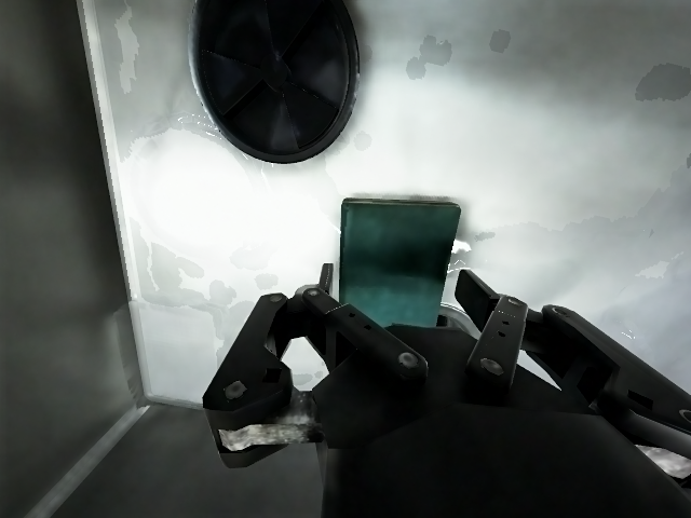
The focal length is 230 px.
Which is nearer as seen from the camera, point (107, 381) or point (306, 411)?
point (306, 411)

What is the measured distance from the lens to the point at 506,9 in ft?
0.376

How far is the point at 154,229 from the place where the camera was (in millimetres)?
165

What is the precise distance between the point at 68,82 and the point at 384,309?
0.735 ft

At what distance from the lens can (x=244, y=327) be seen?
0.088 meters

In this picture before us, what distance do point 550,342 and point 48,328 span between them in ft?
0.903

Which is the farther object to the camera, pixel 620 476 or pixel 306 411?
pixel 306 411

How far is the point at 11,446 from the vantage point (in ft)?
0.426

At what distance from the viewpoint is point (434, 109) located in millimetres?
133

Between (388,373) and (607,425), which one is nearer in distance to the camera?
(607,425)

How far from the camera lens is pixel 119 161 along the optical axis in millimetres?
148

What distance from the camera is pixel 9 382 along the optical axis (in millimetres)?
123

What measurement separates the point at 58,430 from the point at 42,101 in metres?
0.204

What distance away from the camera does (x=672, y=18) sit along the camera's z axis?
0.114 metres

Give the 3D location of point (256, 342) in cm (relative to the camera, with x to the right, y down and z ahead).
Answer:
(-3.2, 3.0, 8.1)

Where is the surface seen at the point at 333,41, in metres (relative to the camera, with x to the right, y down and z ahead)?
(-0.007, -0.115, 0.119)

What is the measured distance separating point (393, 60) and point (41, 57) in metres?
0.174

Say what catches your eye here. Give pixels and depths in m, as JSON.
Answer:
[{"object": "black sink stopper", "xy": [280, 81], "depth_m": 0.119}]
